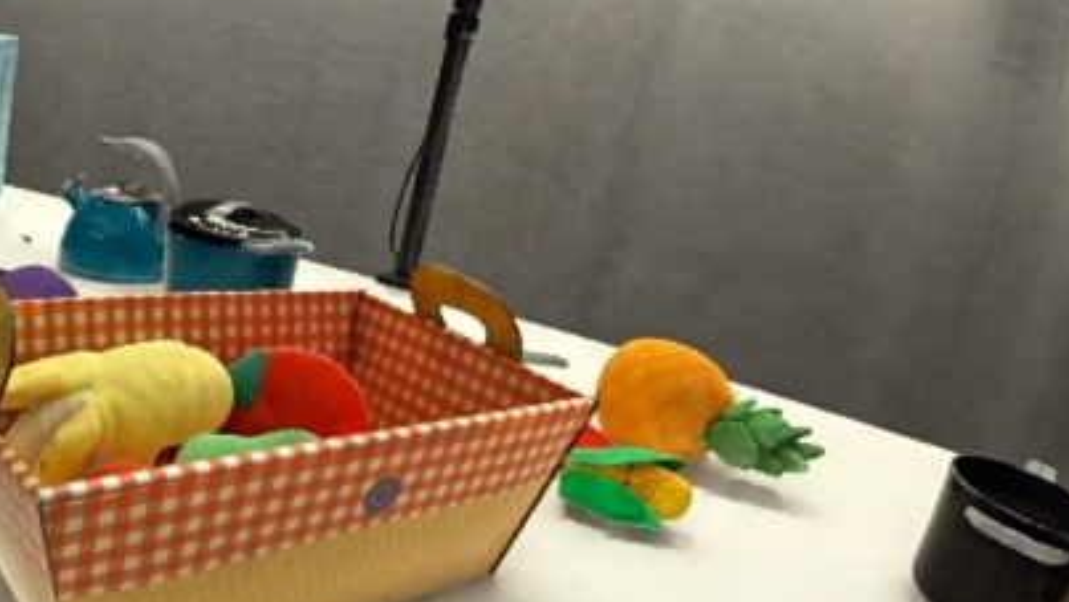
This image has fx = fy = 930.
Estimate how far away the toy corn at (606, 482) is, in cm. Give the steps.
True size ≈ 7.8 cm
Endpoints: (559, 475), (692, 496)
Size in the image = sqrt((692 - 559)^2 + (496 - 475)^2) = 135 px
Distance = focal length * true size / size in the image = 930 * 7.8 / 135 = 53.7 cm
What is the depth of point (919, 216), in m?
1.248
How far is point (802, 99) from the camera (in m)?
1.246
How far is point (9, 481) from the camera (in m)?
0.257
